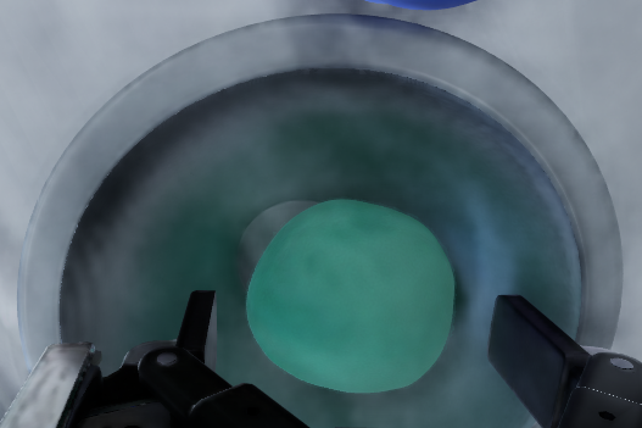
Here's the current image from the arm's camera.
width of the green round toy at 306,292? 6.4 cm
